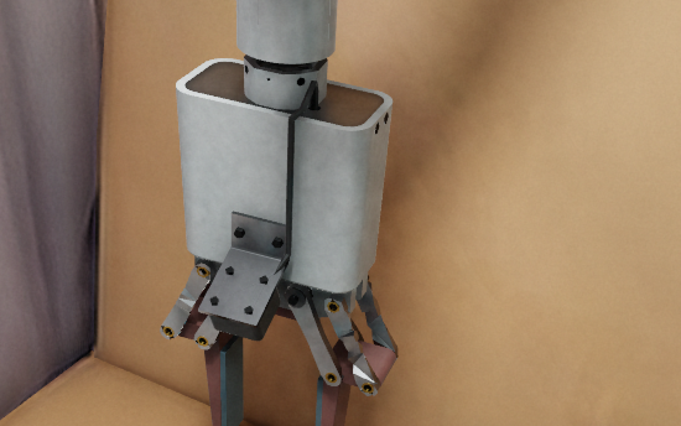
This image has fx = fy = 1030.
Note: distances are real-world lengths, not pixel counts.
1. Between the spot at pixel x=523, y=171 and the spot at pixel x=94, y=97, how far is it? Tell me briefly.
Roughly 11.1 in in a straight line.
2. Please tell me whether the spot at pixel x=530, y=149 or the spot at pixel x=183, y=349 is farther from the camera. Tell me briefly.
It's the spot at pixel x=183, y=349.
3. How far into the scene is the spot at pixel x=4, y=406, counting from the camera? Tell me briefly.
Somewhere near 26.5 in.
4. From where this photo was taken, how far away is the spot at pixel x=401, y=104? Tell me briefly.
22.1 in or so.
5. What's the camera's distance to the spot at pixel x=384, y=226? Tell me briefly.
It's 23.0 in away.
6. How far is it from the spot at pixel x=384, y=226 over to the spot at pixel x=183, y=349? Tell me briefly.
Straight line: 7.2 in.
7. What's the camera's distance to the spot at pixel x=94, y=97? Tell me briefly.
It's about 26.1 in away.
